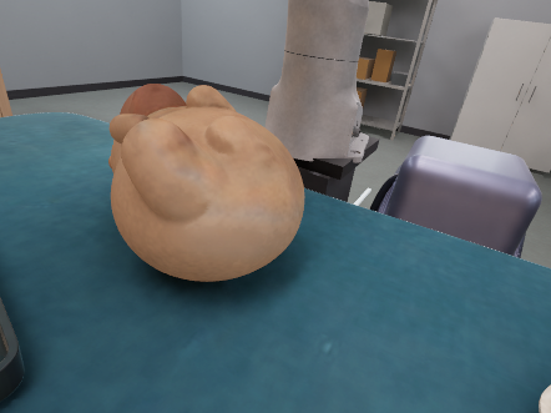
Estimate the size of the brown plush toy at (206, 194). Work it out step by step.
Actual size ≈ 15.1 cm
Opposite edges: (206, 84), (206, 281)
Apparent size = 281 − 84 = 197 px
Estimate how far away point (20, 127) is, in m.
0.510
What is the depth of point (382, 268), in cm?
31.5
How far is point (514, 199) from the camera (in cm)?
49.7
